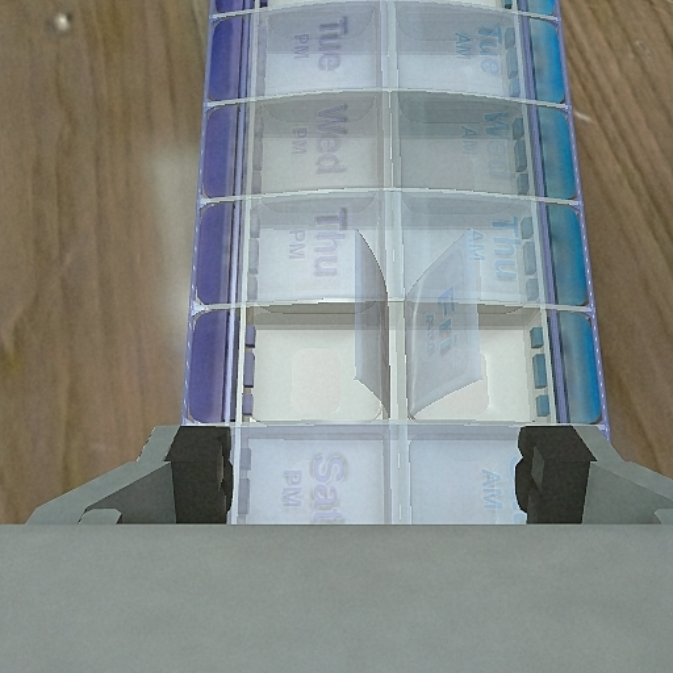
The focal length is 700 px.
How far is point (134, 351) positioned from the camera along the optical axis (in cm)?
20.4

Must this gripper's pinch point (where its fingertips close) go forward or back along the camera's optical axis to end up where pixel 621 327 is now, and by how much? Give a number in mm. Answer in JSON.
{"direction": "forward", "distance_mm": 61}

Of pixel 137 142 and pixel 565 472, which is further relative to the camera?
pixel 137 142

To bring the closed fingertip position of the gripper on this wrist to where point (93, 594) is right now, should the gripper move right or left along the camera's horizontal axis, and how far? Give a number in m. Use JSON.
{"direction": "left", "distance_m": 0.035}

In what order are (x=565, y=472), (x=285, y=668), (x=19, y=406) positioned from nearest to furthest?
(x=285, y=668) < (x=565, y=472) < (x=19, y=406)

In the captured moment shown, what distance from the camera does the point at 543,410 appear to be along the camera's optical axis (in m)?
0.179

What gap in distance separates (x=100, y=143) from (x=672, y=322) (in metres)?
0.186

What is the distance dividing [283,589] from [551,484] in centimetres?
6.6

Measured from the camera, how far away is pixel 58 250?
0.214 metres

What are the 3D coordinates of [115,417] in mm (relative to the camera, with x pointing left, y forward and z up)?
(63, 198, -23)

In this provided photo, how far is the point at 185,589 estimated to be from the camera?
80 mm

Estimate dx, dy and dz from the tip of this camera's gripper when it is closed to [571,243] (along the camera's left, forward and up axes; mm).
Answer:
(-58, 50, 50)

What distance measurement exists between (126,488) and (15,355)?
0.350 ft

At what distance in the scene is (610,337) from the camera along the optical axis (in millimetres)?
207

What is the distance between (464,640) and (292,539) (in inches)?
1.00

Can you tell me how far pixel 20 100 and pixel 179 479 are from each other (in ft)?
0.539

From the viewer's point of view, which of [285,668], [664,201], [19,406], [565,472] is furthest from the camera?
[664,201]

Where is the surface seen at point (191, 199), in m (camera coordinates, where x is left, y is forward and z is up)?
(0.046, 0.219, 0.043)

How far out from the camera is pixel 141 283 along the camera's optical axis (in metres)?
0.211

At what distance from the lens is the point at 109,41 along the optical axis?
0.237 m

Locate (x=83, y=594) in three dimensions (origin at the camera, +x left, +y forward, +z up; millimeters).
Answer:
(29, 79, -29)

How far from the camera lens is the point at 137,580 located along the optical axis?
0.267 ft

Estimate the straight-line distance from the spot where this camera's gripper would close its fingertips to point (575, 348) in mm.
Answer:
72

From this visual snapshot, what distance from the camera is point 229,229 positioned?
0.196 m

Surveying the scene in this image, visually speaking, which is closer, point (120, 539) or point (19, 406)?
point (120, 539)

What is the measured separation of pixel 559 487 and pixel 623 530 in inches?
1.43

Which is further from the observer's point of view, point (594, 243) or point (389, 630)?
point (594, 243)
